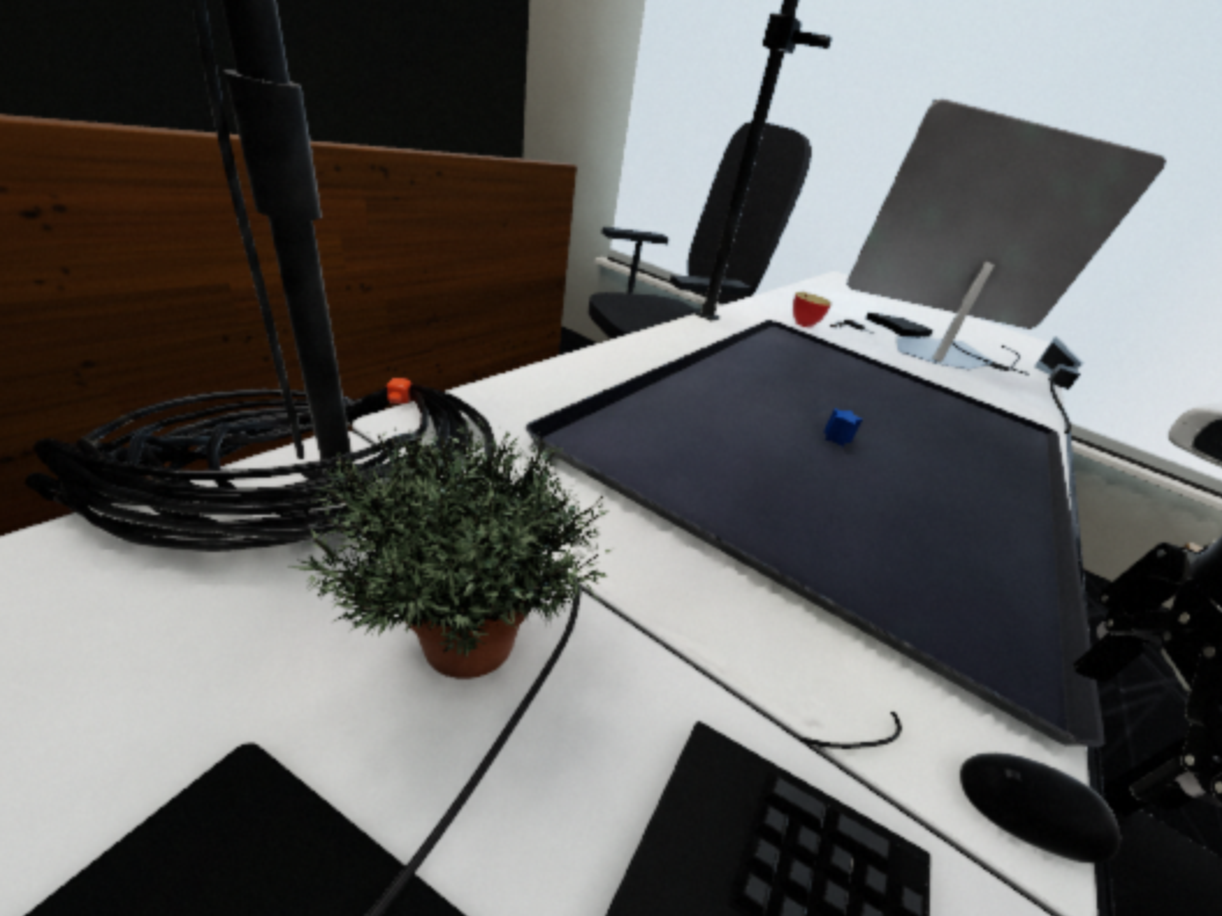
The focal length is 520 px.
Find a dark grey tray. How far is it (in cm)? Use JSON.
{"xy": [743, 460], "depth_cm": 67.3}
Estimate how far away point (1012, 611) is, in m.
0.536
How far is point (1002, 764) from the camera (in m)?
0.362
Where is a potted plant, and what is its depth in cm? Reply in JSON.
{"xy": [490, 539], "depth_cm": 27.3}
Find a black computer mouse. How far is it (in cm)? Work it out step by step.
Pixel: (1039, 812)
Endpoints: (1022, 841), (1058, 770)
Apparent size = √((1058 - 1022)² + (841 - 770)²) = 80 px
Physical size ≈ 5.7 cm
Distance = focal length × physical size / apparent size = 520 × 5.7 / 80 = 37.0 cm
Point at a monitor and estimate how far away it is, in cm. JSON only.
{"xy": [995, 216], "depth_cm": 107.9}
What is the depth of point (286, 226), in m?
0.339
